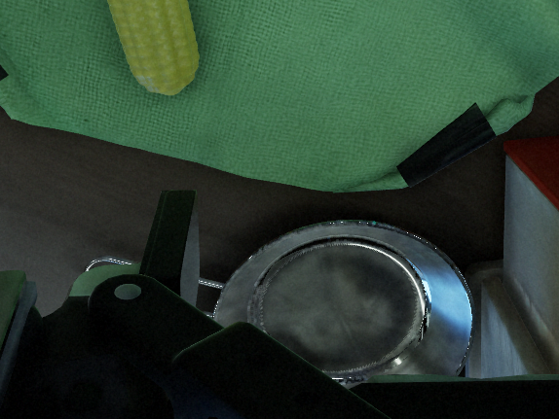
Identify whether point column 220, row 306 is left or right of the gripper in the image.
Left

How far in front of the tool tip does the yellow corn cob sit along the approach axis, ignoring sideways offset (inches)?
Around 5.7 in

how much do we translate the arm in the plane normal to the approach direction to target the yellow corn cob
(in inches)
2.8 in left, then 0.3 in up

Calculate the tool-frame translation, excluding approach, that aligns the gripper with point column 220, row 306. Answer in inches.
1.9 in left, then 5.5 in down

